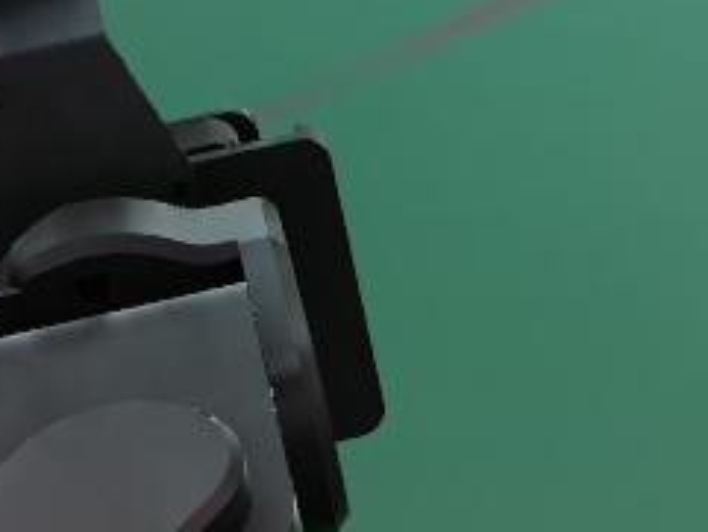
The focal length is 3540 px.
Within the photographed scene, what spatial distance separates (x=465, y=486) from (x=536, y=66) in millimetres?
178

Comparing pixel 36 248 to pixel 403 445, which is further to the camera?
pixel 403 445

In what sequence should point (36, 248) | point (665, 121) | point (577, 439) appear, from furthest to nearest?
point (665, 121), point (577, 439), point (36, 248)

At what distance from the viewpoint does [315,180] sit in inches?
28.23

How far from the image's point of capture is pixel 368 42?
1.05 meters

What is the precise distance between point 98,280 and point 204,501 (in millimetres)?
115

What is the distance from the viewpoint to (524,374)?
0.93 metres

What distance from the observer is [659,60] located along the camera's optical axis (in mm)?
1026

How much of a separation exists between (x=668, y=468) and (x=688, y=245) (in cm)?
8.8

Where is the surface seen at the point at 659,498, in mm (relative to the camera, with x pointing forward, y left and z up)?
(884, -76, -58)

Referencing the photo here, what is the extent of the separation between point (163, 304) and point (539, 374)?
0.30 metres

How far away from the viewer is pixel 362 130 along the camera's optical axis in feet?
3.35

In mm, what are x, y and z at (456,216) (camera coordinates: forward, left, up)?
(983, -29, 14)

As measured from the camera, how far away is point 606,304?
3.099 ft

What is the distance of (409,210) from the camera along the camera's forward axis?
988 mm

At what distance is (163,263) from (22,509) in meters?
0.10

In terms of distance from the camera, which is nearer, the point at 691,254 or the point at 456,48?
the point at 691,254

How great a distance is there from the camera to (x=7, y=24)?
0.70 metres

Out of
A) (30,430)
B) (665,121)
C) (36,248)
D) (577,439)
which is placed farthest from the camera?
(665,121)

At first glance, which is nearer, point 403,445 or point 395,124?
point 403,445

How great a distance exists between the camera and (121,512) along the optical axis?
22.29 inches

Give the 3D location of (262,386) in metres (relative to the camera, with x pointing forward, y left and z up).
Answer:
(0.610, 0.016, -0.021)

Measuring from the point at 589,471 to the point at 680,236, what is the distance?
9.5cm
